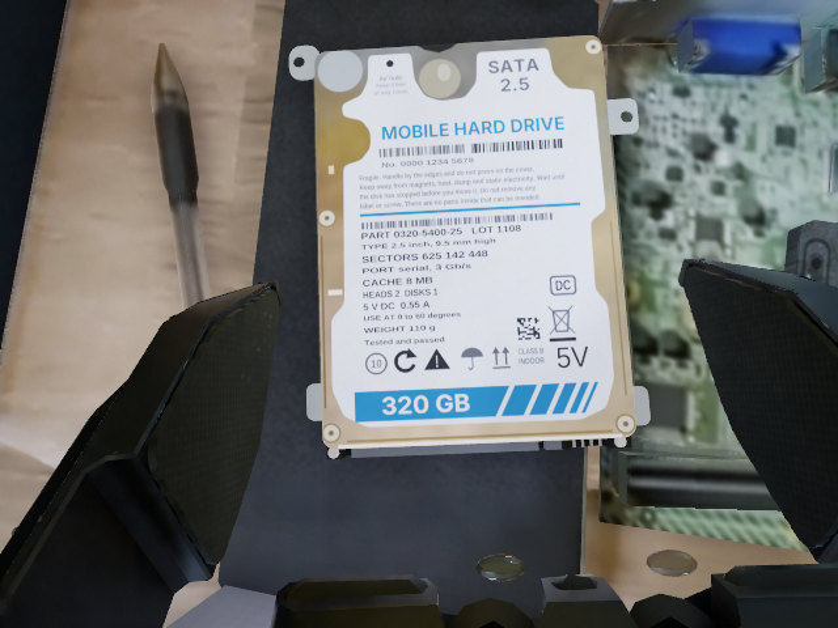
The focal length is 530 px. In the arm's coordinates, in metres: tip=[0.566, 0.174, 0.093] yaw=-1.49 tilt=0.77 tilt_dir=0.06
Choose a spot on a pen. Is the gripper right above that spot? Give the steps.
Pen: at (181, 158)
Spot straight below the gripper: (472, 291)
Gap right in the picture: about -0.082 m
Gap up in the picture: about 0.050 m
Picture right, in the arm's axes = (cos(yaw), sin(yaw)) = (cos(-1.49), sin(-1.49)) = (0.081, -0.997)
Picture up, in the arm's axes = (-sin(yaw), cos(yaw)) = (0.997, 0.081)
Move = gap right * picture right + gap up * picture up = -0.082 * (0.081, -0.997) + 0.050 * (0.997, 0.081) = (0.043, 0.086) m
New position = tip + move = (0.566, 0.174) + (0.043, 0.086) = (0.609, 0.260) m
Length of the move = sqrt(0.043^2 + 0.086^2) = 0.096 m
Lined up (within 0.02 m)? 0.096 >= 0.02, so no
